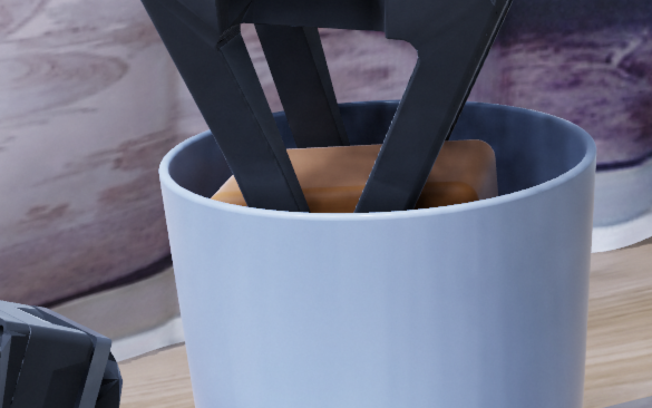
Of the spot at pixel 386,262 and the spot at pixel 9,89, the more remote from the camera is the spot at pixel 9,89.
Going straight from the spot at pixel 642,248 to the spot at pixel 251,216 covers 75.7 centimeters.
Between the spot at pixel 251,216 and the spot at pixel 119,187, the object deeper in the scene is the spot at pixel 119,187.
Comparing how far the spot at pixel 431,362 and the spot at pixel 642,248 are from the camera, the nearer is the spot at pixel 431,362.
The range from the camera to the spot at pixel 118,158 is 80.6 centimeters.
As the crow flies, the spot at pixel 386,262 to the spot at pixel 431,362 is 2.2 centimeters.
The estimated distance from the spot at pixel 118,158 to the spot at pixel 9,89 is 7.7 centimeters.
